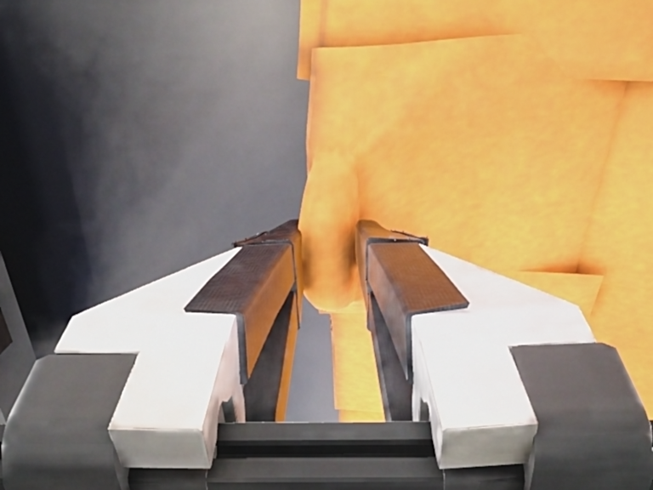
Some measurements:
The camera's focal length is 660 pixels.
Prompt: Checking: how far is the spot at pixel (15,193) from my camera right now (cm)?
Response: 28.6 centimeters

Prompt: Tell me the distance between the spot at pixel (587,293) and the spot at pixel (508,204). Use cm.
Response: 4.3 centimeters

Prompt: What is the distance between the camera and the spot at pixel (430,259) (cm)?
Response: 12.4 centimeters

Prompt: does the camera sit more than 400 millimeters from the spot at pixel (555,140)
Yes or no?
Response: no

